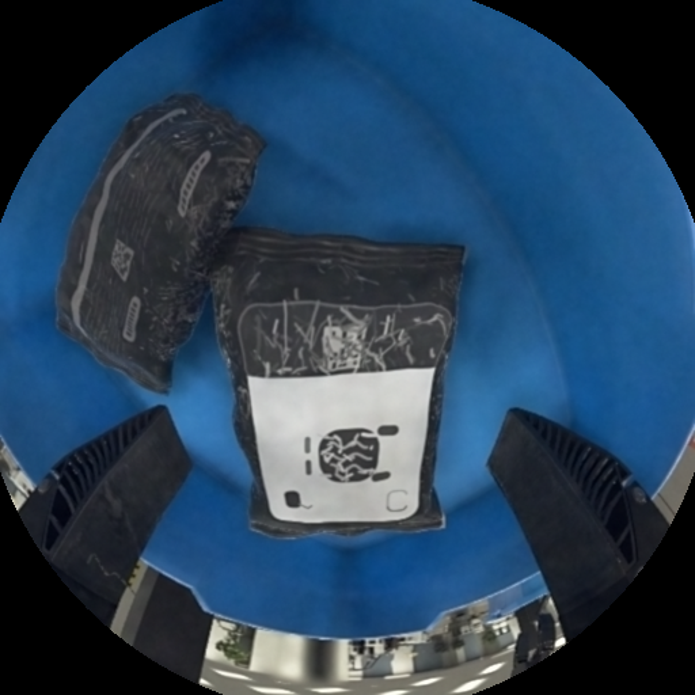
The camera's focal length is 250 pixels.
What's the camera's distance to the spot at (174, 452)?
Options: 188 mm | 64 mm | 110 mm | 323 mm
64 mm

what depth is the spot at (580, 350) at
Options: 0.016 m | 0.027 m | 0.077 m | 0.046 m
0.077 m

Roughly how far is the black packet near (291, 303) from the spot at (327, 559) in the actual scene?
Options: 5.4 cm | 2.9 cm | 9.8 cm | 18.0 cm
18.0 cm

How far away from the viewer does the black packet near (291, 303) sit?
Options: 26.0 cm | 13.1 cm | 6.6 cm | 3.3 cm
6.6 cm

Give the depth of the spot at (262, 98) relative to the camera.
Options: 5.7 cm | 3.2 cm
5.7 cm

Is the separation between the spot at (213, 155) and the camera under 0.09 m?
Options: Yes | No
Yes

